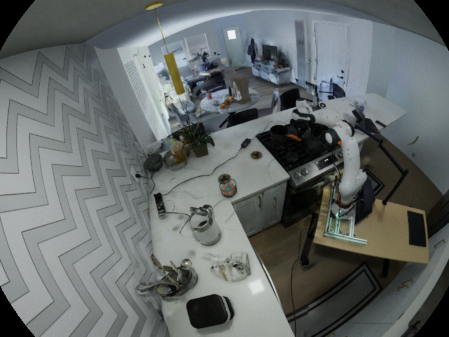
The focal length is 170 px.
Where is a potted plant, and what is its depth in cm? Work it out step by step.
Position in the image: (199, 145)
Endpoints: (181, 127), (207, 147)
Span in the image = sqrt((207 - 181)^2 + (147 - 127)^2) = 33 px
Real span ≈ 29.8 cm
Distance from the camera = focal length * real span / span in the image = 170 * 29.8 / 33 = 153.5 cm
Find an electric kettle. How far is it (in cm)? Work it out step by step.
Position in the image: (211, 231)
Endpoints: (191, 229), (215, 220)
Span in the image = sqrt((215 - 191)^2 + (229 - 220)^2) = 26 px
Real span ≈ 14.2 cm
Distance from the camera = focal length * real span / span in the image = 170 * 14.2 / 26 = 92.8 cm
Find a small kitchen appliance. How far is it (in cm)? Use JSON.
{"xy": [208, 316], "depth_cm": 53.4}
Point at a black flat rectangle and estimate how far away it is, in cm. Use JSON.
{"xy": [413, 219], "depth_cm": 84.4}
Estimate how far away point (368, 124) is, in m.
1.534
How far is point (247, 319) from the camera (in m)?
0.670
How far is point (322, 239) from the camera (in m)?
1.072
